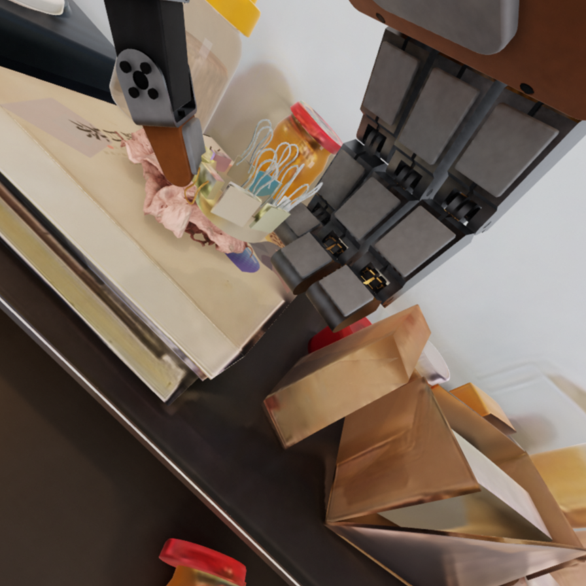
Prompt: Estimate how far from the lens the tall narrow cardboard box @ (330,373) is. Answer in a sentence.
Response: The tall narrow cardboard box @ (330,373) appears at a camera distance of 225 mm.

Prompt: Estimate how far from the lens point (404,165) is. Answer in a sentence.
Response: Point (404,165) appears at a camera distance of 163 mm.

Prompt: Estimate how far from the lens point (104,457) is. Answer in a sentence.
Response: Point (104,457) appears at a camera distance of 249 mm.

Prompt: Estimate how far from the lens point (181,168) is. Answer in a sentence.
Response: Point (181,168) appears at a camera distance of 143 mm.

